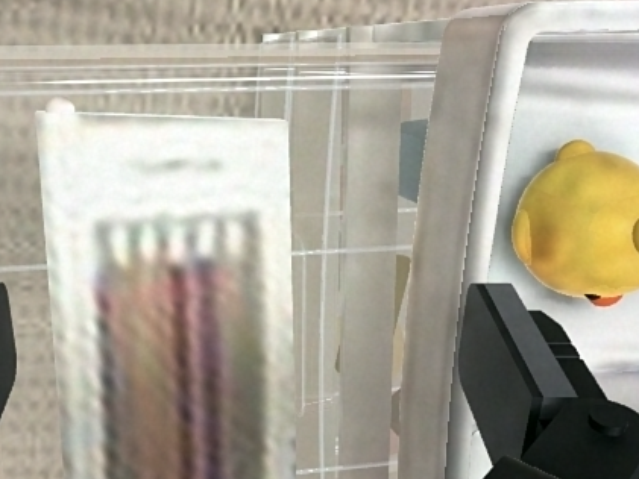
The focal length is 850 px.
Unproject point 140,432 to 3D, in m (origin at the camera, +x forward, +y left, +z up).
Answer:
(0.249, 0.053, -0.058)

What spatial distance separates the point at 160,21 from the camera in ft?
1.17

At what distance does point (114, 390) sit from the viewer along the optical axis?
0.24 m

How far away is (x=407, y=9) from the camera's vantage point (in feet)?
1.27

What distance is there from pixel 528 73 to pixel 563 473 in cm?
11.7

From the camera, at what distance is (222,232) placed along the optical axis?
244 millimetres

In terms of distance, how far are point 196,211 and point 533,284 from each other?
0.09 m

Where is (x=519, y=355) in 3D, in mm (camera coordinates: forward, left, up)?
(136, -31, -18)

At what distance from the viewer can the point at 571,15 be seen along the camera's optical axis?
0.17m

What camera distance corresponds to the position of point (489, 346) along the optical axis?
147mm

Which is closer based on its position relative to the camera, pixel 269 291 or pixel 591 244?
pixel 591 244

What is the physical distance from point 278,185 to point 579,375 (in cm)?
12.4

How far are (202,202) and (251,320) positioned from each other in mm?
39

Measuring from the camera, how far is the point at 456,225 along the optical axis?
18.9 centimetres

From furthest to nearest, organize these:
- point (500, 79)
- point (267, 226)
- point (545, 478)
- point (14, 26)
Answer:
point (14, 26)
point (267, 226)
point (500, 79)
point (545, 478)

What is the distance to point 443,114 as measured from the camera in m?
0.20

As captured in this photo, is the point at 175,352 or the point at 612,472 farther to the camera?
the point at 175,352
